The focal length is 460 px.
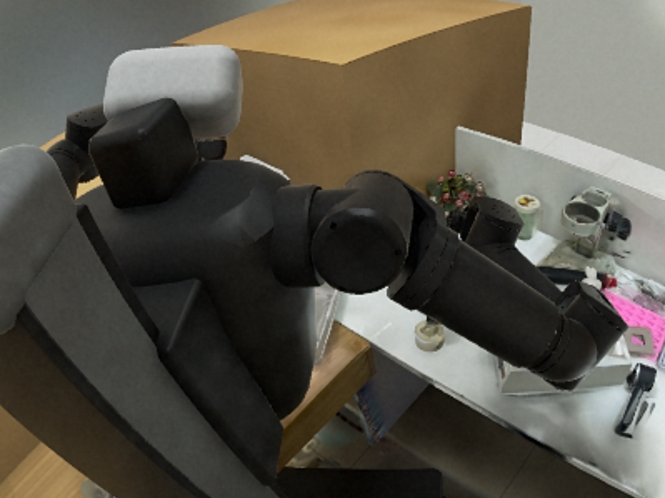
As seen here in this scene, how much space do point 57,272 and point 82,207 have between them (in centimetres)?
5.0

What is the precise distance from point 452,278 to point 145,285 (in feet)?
0.947

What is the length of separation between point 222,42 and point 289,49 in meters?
0.345

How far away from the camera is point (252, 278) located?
427mm

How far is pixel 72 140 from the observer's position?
2.411 feet

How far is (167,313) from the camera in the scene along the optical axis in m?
0.379

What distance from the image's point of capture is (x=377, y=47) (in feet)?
3.149

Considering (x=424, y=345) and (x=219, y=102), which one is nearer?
(x=219, y=102)

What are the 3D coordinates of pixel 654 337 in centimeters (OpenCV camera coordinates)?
(72.8, 19.3, 85.9)

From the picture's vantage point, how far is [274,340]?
0.476 metres

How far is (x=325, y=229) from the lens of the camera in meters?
0.399

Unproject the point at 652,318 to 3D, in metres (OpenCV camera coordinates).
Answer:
(0.751, 0.155, 0.898)

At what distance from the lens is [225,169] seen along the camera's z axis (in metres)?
0.475

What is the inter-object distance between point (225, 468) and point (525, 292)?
0.360 m

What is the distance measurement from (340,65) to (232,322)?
0.637 metres

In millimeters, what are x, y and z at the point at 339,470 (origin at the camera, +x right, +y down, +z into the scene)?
(-4, 648, 1264)

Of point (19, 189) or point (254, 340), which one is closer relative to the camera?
point (19, 189)

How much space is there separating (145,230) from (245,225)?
3.95 inches

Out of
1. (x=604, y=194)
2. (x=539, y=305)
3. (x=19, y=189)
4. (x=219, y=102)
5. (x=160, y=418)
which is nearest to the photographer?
(x=19, y=189)

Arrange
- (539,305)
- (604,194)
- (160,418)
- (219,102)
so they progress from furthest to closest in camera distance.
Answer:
1. (604,194)
2. (219,102)
3. (539,305)
4. (160,418)

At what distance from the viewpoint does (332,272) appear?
0.412 m

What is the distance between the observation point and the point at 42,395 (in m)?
0.283

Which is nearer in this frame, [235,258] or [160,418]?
[160,418]
